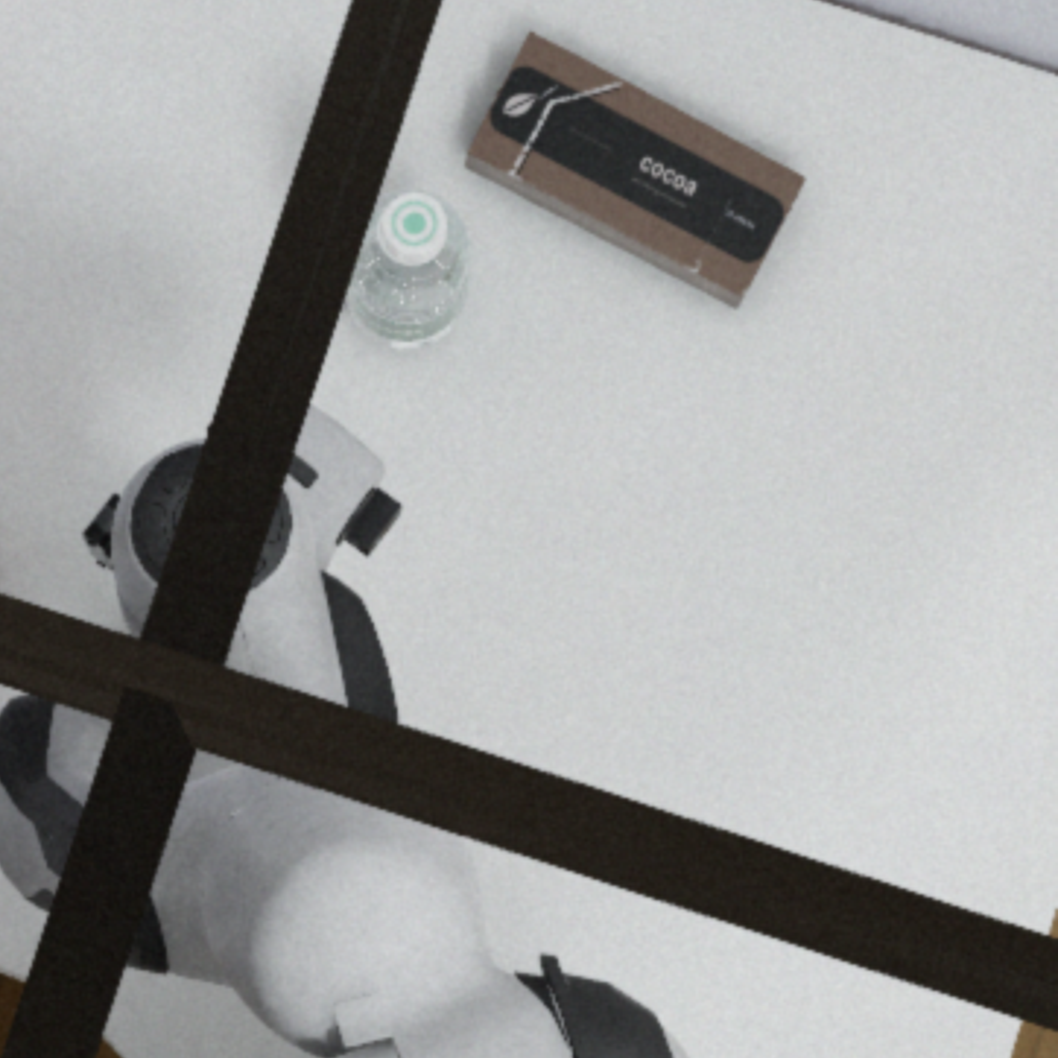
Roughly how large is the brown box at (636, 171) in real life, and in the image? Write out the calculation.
Actual size ~ 14.9 cm
Opposite edges: (494, 97), (771, 242)
Size in the image = sqrt((771 - 494)**2 + (242 - 97)**2) = 313 px
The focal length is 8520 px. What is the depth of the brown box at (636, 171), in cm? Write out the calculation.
Depth = focal length * actual size / size in the image = 8520 * 14.9 / 313 = 405.6 cm
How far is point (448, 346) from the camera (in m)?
4.089
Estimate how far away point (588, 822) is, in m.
2.007
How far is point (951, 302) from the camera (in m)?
4.084
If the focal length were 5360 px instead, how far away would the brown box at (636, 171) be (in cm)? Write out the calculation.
Depth = focal length * actual size / size in the image = 5360 * 14.9 / 313 = 255.2 cm
